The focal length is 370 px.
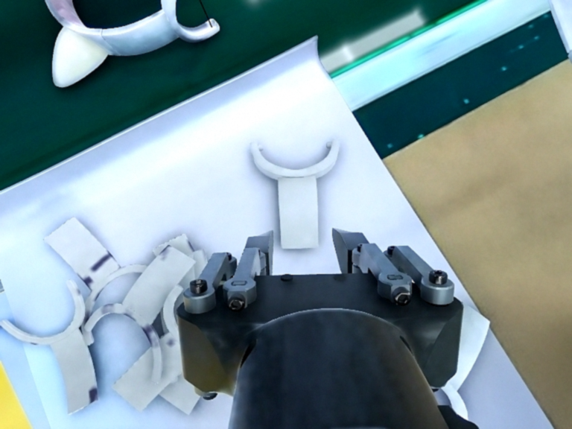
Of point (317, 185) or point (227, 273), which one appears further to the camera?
point (317, 185)

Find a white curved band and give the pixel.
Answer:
[82, 394]

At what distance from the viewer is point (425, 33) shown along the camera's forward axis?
328 mm

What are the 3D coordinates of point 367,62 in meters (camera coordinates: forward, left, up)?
(0.323, -0.070, 0.131)

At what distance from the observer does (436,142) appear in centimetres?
30.9

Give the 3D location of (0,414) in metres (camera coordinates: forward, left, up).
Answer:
(0.272, 0.208, -0.145)

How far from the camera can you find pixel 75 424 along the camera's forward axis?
0.269 metres

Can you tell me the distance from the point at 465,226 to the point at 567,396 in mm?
138

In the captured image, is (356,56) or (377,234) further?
(356,56)

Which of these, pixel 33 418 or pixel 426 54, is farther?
pixel 426 54

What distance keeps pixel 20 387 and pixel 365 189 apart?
0.981 feet

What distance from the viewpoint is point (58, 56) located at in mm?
313

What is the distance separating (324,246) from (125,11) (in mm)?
284

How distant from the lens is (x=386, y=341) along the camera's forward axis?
0.280 ft

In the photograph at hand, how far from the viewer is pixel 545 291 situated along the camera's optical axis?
11.20 inches

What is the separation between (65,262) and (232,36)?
0.239m

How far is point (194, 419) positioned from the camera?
0.270 metres

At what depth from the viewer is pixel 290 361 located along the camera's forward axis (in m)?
0.077
